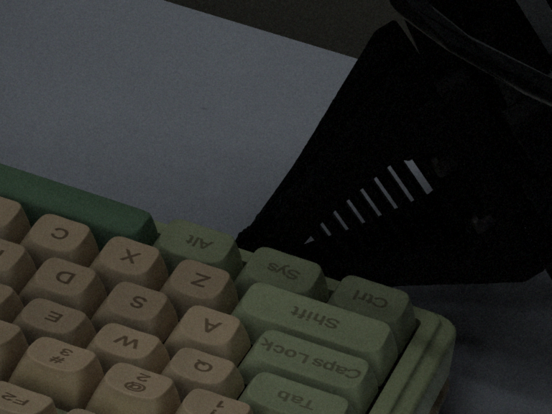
- In terms of distance from the camera, by what margin does the spot at x=360, y=6 exceed the spot at x=68, y=402?
- Around 1995 mm
- For the spot at x=213, y=310 and the spot at x=231, y=88, whose distance to the camera is larger?
- The spot at x=231, y=88
- Pick the nearer of the spot at x=348, y=388 and the spot at x=261, y=16.
- The spot at x=348, y=388
- Guess how far the spot at x=102, y=378 is from the lens.
- Around 516 mm
